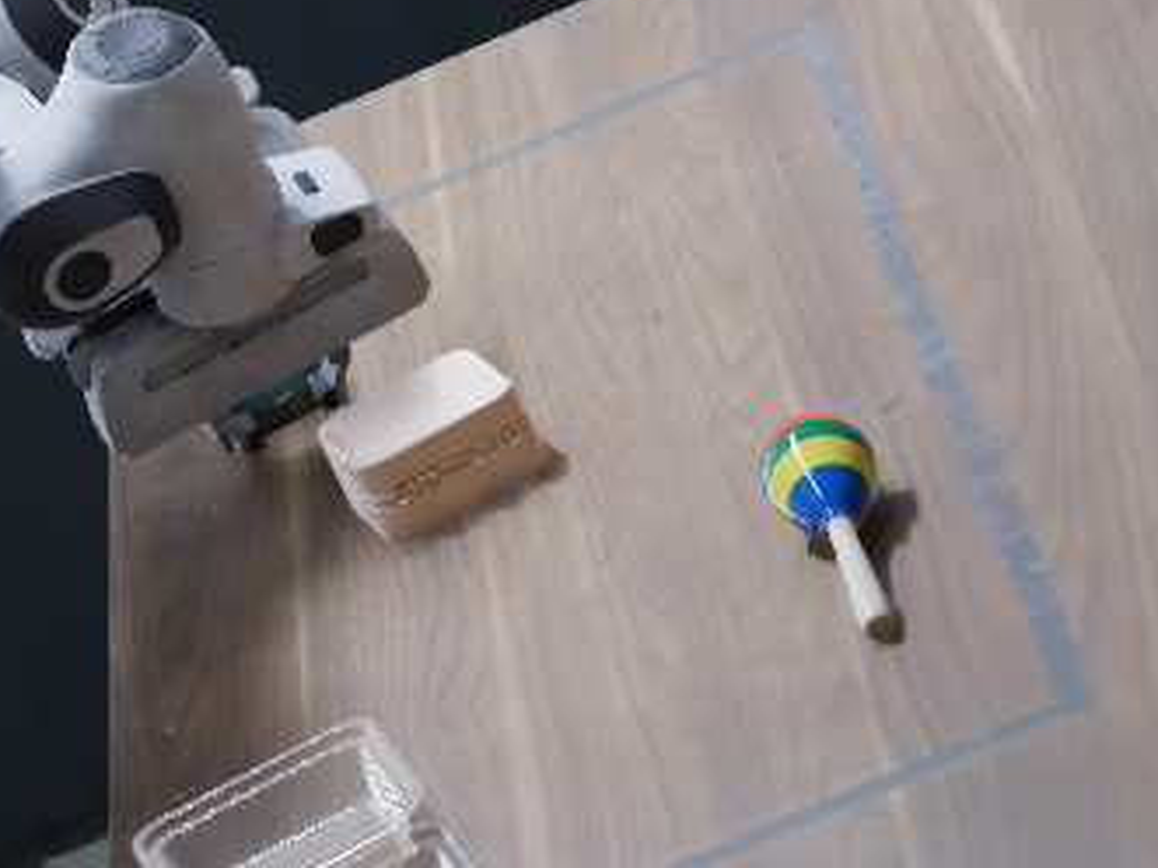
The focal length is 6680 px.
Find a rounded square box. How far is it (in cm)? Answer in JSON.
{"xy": [442, 435], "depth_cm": 353.0}
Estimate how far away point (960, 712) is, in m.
3.070
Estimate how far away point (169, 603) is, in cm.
361.2
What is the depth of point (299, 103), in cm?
540.5
